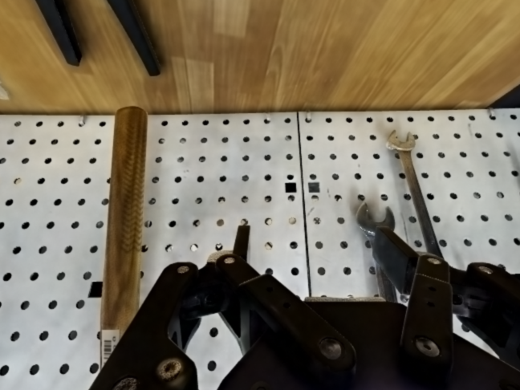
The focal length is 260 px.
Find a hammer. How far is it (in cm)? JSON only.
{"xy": [126, 271], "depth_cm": 19.3}
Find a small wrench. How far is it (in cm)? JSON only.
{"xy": [429, 233], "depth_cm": 23.7}
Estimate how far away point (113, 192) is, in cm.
21.0
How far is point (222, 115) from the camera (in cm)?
32.0
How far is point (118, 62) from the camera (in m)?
0.253
